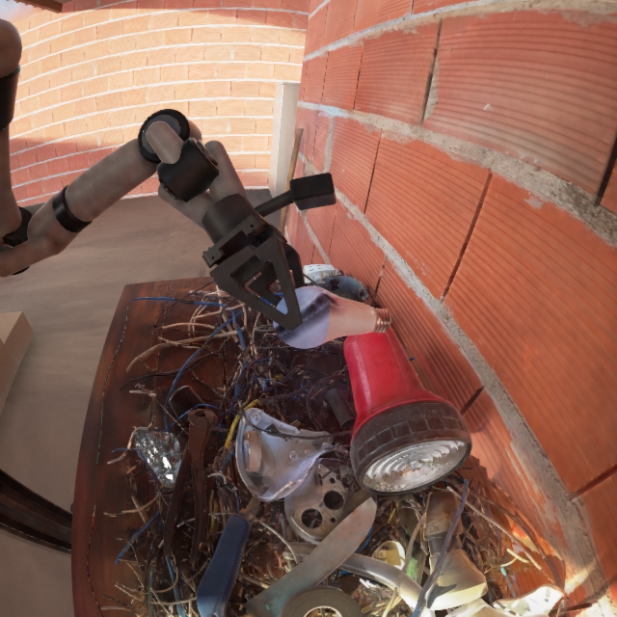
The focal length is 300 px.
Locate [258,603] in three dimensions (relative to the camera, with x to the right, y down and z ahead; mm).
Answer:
(-45, 268, 179)

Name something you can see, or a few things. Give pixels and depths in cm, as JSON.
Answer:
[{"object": "red flashlight", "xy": [399, 445], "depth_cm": 23.0}, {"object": "wooden handled kitchen knife", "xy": [271, 604], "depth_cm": 18.0}, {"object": "white light bulb", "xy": [350, 316], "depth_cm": 28.4}, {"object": "dark grey tape roll", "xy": [301, 608], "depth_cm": 17.0}]

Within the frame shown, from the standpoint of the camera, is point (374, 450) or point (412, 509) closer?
point (374, 450)

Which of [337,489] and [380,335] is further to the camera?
[380,335]

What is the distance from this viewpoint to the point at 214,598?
17.4 cm

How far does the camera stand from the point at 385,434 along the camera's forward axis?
0.805 ft

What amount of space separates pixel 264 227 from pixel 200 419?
0.764 ft

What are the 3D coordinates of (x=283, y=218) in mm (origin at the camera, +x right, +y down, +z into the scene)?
(-106, -387, 1264)

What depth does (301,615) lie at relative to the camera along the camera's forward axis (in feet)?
0.54

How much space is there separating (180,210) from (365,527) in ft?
1.24

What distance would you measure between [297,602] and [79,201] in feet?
1.55

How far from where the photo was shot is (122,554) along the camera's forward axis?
212 millimetres

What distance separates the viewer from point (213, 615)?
161 mm

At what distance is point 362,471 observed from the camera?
0.808ft

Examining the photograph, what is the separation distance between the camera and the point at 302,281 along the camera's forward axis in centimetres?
33.1

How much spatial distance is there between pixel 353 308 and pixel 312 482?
18.9 centimetres

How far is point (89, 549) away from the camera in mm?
207

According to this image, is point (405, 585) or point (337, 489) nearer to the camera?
point (405, 585)
